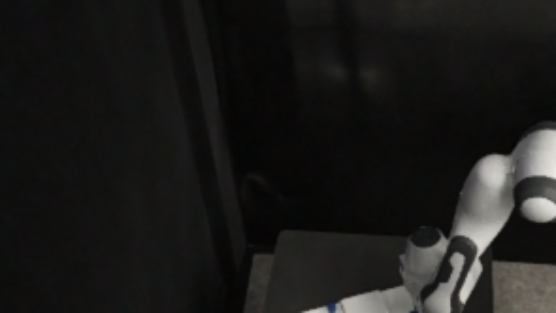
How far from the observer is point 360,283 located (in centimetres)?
200.5

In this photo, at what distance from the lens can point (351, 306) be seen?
193.1 cm

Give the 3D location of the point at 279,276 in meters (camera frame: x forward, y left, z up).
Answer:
(2.052, -0.006, -0.324)

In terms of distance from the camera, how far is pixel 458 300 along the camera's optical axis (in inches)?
62.70

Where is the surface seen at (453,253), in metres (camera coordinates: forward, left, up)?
(1.519, -0.358, -0.200)

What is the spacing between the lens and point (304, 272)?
6.735 feet

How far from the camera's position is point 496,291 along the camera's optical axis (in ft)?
9.38

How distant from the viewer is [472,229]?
1.49 meters

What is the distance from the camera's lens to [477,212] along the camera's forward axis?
1459mm

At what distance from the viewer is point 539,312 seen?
276.7cm

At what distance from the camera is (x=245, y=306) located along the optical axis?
2.93 metres

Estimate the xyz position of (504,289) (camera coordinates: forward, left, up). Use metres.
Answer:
(2.861, -0.883, -0.521)
